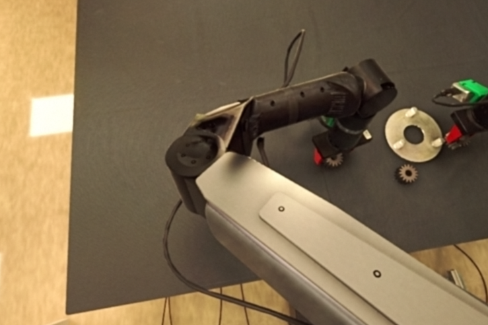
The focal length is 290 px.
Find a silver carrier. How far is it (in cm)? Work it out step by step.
Pixel: (429, 148)
Opposite edges: (392, 114), (434, 157)
Apparent size = sqrt((434 - 392)^2 + (157 - 114)^2) = 60 px
True size ≈ 13.7 cm
Distance from the camera = focal length * true size / apparent size = 290 * 13.7 / 60 = 66.2 cm
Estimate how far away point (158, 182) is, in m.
0.645
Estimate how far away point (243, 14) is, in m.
0.793
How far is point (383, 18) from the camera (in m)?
0.805
